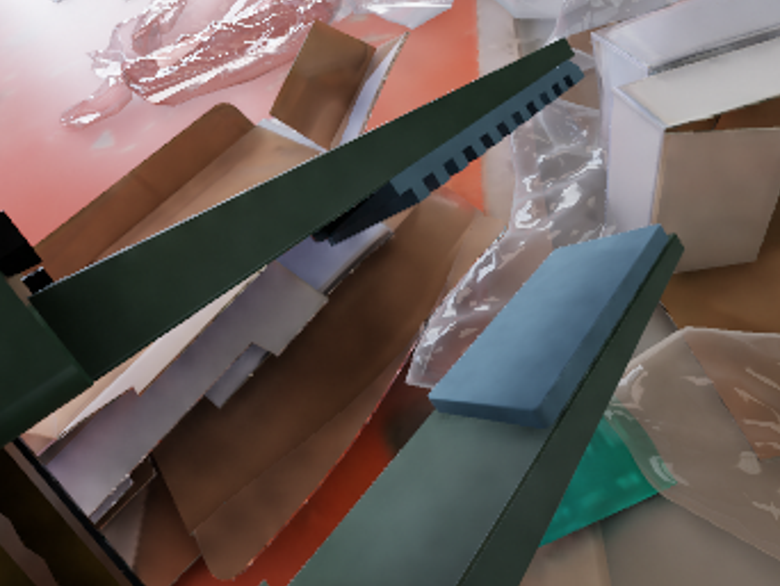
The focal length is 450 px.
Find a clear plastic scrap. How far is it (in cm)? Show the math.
Pixel: (99, 106)
Edges: (68, 127), (126, 86)
Apparent size = √((126 − 68)² + (127 − 86)²) = 71 px
Actual size ≈ 8.4 cm
Depth = focal length × actual size / apparent size = 450 × 8.4 / 71 = 53.2 cm
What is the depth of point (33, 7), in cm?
97.3
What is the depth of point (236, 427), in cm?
22.5
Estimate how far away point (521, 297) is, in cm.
8.5
